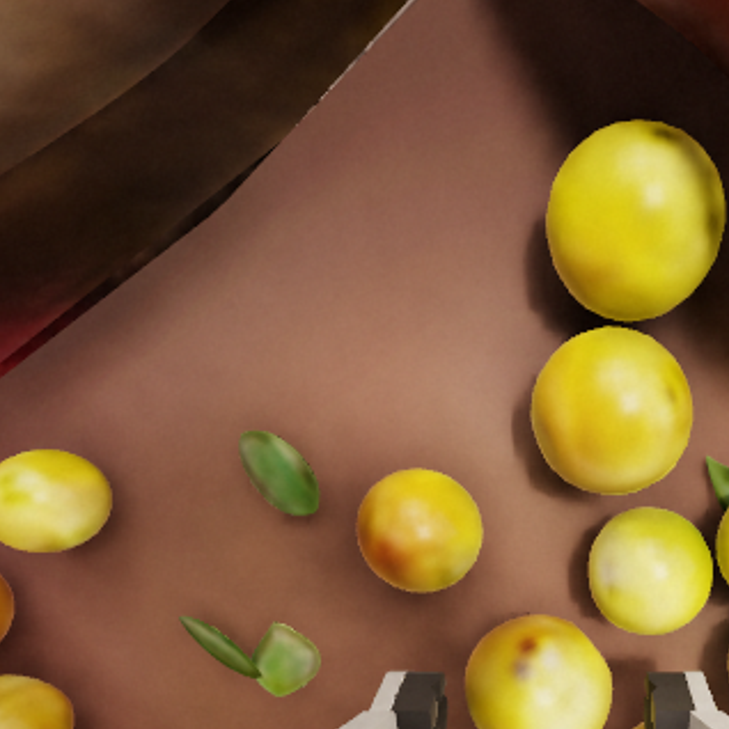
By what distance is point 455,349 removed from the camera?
0.16 m

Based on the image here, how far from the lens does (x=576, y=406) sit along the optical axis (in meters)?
0.11

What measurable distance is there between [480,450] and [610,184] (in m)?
0.08

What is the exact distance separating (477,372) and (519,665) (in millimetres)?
78

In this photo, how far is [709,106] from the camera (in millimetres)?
132

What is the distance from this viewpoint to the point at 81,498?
0.18 m

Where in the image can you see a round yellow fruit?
[526,709]

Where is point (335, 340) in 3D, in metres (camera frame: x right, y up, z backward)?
(-0.001, 0.003, -0.170)

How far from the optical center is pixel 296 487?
17.5 centimetres

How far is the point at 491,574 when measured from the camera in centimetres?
15.8

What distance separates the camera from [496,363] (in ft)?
0.51

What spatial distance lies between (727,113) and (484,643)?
144 mm

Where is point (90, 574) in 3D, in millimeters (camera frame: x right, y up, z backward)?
(-76, -70, -206)

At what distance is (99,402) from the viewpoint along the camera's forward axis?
19.7 centimetres
